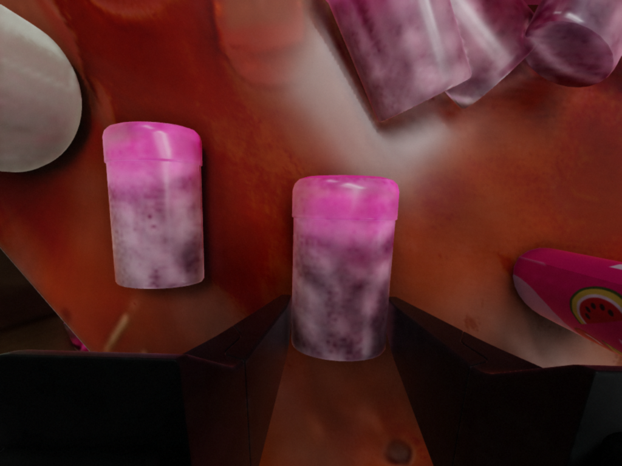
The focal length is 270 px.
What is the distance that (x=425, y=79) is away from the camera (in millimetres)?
92

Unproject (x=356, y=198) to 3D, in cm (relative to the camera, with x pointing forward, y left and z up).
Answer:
(8.4, -1.4, 1.1)

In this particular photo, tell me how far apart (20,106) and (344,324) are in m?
0.132

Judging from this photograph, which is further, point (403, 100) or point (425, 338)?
point (403, 100)

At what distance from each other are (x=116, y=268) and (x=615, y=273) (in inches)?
6.70

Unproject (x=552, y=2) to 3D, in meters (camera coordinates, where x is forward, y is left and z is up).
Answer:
(0.082, -0.074, 0.071)

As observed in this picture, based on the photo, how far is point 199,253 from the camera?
0.362ft

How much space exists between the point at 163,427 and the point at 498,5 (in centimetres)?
14.0

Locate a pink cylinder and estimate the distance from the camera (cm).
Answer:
[575,306], 9.0 cm

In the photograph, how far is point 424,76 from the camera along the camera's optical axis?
0.092 metres

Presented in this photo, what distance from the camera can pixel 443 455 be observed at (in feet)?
0.214

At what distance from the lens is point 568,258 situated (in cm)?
10.0

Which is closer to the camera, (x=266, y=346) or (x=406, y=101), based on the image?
(x=266, y=346)

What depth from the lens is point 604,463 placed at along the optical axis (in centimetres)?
3.5

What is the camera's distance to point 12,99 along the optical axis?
8.8 cm

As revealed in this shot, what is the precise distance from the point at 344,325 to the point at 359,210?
3.9cm

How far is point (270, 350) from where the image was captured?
7.5cm

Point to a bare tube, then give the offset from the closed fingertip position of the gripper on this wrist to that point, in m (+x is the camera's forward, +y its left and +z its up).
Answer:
[351,255], offset (-0.021, -0.003, 0.023)
